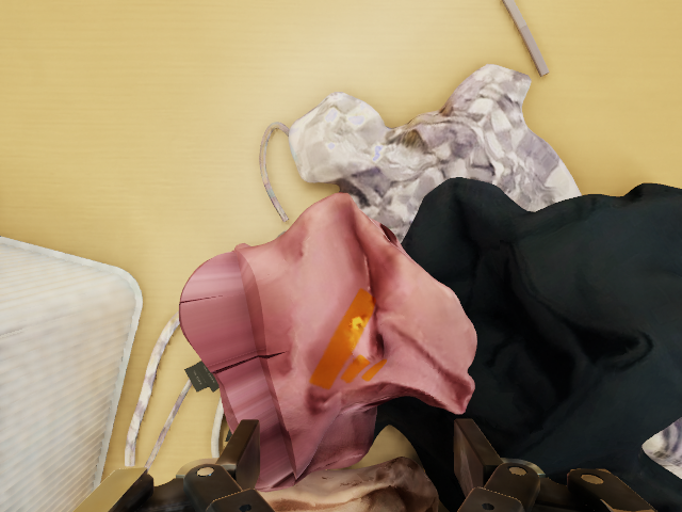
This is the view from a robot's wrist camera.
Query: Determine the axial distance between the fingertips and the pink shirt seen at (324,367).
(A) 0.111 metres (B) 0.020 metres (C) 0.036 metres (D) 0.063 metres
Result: (C)
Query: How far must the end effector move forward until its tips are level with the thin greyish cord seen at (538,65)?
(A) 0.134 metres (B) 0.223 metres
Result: (A)
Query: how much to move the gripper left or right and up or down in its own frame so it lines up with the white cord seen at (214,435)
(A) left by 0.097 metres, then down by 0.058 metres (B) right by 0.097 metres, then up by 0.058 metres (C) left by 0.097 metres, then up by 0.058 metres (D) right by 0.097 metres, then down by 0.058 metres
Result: (A)
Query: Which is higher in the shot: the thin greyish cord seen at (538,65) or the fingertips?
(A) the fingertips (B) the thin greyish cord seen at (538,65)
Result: (B)
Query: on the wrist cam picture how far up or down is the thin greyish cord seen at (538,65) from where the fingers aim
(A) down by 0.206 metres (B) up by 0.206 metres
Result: (B)
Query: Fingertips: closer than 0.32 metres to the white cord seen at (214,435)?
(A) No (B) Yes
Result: (B)
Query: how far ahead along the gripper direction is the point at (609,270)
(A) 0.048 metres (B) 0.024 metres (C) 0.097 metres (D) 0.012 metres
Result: (A)
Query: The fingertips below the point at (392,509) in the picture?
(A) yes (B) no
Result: (B)
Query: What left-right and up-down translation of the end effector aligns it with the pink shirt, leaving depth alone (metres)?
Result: Left by 0.014 metres, then up by 0.019 metres.
